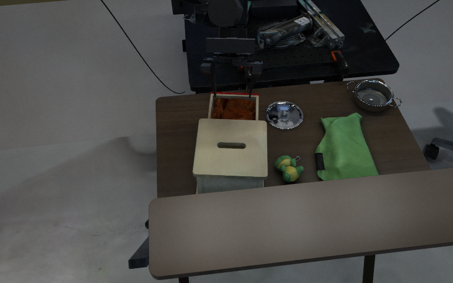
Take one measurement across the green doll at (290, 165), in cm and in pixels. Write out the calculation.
Real size: about 5.9 cm
Edge pixels: (283, 155), (298, 177)
Apparent size = sqrt((298 - 283)^2 + (177 - 155)^2) = 27 px
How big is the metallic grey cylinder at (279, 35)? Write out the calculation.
Real size: about 17.6 cm
Edge pixels: (258, 43), (312, 24)
Apparent size = sqrt((312 - 258)^2 + (43 - 24)^2) = 57 px
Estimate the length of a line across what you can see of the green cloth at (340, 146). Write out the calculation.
Real size: about 12.4 cm
Edge pixels: (315, 151), (366, 143)
Apparent size = sqrt((366 - 315)^2 + (151 - 143)^2) = 52 px
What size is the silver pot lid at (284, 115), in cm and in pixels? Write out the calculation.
Real size: about 9.7 cm
Edge pixels: (264, 115), (303, 115)
Apparent size = 303 - 264 = 39 px
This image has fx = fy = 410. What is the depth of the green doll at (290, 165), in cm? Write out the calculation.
Distance = focal length * real size / apparent size = 410 * 5.9 / 27 = 89.6 cm
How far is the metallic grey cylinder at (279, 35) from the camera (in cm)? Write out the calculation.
Distance = focal length * real size / apparent size = 410 * 17.6 / 57 = 126.6 cm
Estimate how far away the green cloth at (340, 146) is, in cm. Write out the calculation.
Distance = focal length * real size / apparent size = 410 * 12.4 / 52 = 97.8 cm
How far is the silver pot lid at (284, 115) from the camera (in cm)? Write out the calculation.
Distance = focal length * real size / apparent size = 410 * 9.7 / 39 = 102.0 cm
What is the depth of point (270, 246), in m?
0.695
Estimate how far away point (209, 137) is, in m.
0.869
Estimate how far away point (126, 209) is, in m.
1.703
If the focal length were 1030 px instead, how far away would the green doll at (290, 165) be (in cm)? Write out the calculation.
Distance = focal length * real size / apparent size = 1030 * 5.9 / 27 = 225.1 cm
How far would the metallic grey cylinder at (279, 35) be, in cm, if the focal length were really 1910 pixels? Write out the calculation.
Distance = focal length * real size / apparent size = 1910 * 17.6 / 57 = 589.8 cm
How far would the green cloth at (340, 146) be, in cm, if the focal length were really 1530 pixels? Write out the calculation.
Distance = focal length * real size / apparent size = 1530 * 12.4 / 52 = 364.8 cm
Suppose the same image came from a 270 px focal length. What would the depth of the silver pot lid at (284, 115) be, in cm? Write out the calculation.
Distance = focal length * real size / apparent size = 270 * 9.7 / 39 = 67.2 cm
